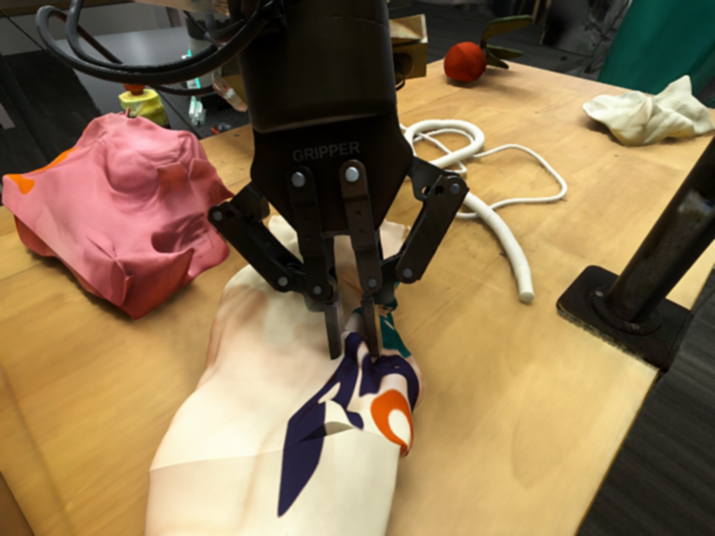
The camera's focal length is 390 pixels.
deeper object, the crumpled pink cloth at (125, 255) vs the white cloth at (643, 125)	The white cloth.
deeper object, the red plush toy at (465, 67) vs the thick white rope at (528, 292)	The red plush toy.
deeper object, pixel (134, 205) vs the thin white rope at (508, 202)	The thin white rope at (508, 202).
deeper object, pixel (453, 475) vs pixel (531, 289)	Pixel (531, 289).
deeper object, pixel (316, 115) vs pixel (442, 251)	Pixel (442, 251).
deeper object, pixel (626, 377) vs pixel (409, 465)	Pixel (626, 377).
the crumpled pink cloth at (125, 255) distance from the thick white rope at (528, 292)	33 cm.
